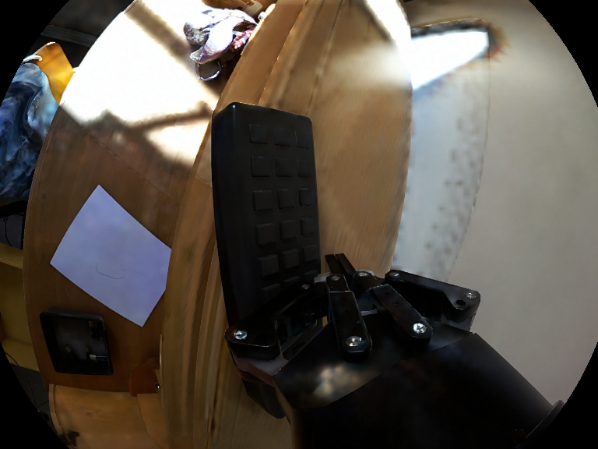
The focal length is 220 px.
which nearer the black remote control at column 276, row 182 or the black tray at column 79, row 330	The black remote control.
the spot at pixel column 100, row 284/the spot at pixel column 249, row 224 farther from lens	The spot at pixel column 100, row 284.
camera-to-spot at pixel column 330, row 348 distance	7.3 centimetres.
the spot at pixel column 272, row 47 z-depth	17.3 centimetres.
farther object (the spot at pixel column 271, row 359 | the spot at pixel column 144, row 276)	The spot at pixel column 144, row 276.
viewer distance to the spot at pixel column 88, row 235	32.0 centimetres.
